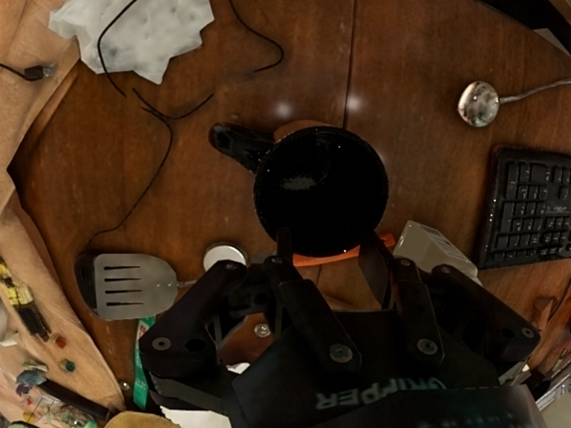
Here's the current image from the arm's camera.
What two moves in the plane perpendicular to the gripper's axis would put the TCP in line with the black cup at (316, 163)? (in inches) 0.3 in to the right; 1.0 in up
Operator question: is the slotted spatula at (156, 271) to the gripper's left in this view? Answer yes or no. yes
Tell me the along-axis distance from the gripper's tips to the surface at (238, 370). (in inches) approximately 4.1 in
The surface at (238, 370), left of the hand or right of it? left
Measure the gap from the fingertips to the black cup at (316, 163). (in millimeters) approximately 111 mm
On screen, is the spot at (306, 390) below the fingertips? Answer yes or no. yes
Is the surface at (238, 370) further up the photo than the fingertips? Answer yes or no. no
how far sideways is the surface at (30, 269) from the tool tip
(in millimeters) 313 mm to the left
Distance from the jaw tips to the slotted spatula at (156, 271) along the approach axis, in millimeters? approximately 101 mm
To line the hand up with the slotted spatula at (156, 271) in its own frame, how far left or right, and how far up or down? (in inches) 5.8 in to the left; 3.3 in down
